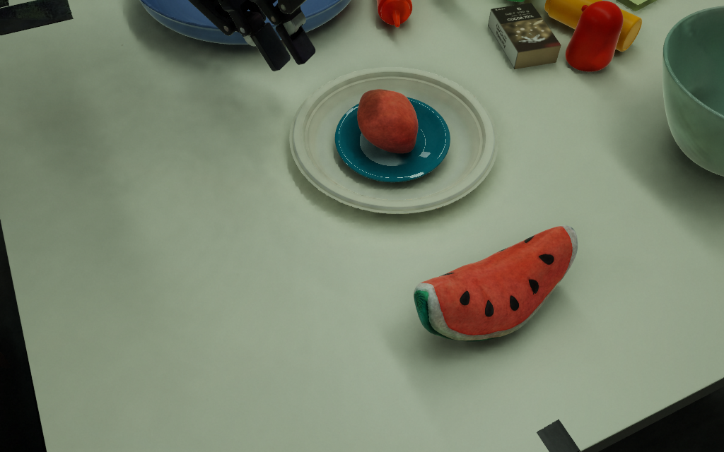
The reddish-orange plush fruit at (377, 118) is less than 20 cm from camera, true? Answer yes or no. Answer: no
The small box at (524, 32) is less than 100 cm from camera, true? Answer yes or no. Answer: yes
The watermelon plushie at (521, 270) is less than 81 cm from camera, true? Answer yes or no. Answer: yes
